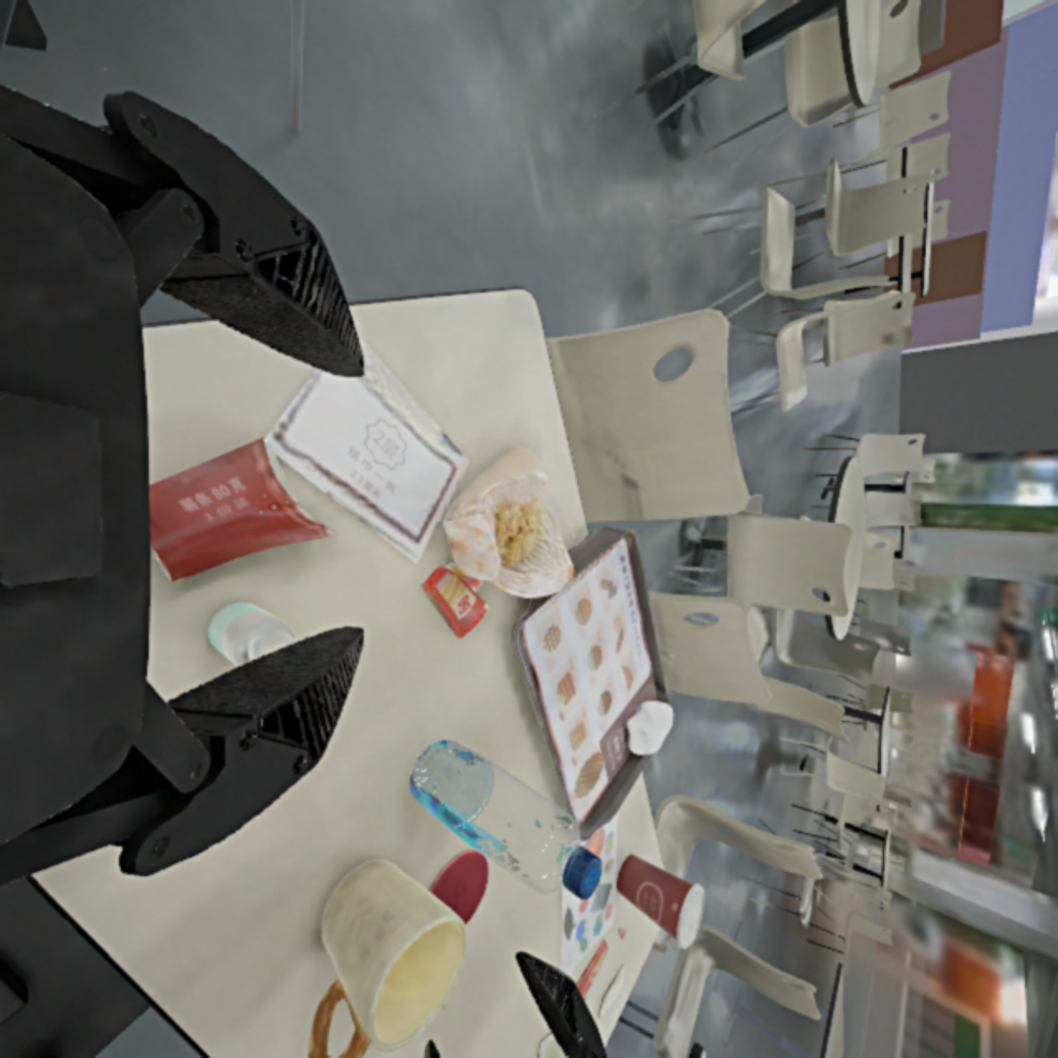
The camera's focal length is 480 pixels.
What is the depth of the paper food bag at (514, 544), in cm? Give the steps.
Physical size ≈ 15.4 cm
Endpoints: (478, 476), (542, 596)
Size in the image = √((542 − 478)² + (596 − 476)²) = 136 px
Distance from the camera = focal length × physical size ÷ size in the image = 480 × 15.4 ÷ 136 = 54.4 cm
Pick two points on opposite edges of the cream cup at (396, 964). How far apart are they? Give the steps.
Physical size ≈ 11.1 cm
Endpoints: (330, 957), (461, 971)
Size in the image = √((461 − 330)² + (971 − 957)²) = 132 px
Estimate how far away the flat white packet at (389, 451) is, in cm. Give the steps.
Physical size ≈ 17.1 cm
Endpoints: (304, 385), (450, 499)
Size in the image = √((450 − 304)² + (499 − 385)²) = 185 px
Distance from the camera = focal length × physical size ÷ size in the image = 480 × 17.1 ÷ 185 = 44.4 cm
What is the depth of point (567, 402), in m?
0.903
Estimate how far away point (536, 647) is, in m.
0.613
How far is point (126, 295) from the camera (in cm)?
6.6
